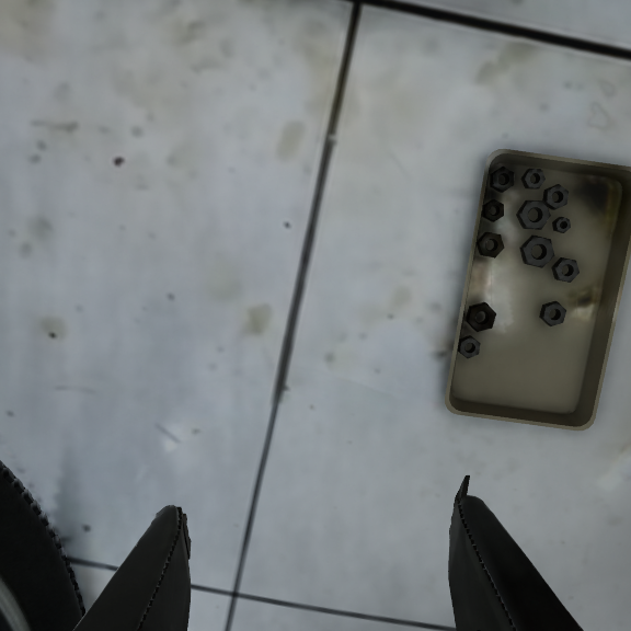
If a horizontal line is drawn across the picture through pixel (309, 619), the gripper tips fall above it.
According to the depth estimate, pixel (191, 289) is 0.395 m from the camera.
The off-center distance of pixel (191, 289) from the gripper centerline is 0.085 m to the left.
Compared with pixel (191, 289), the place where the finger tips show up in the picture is lower.
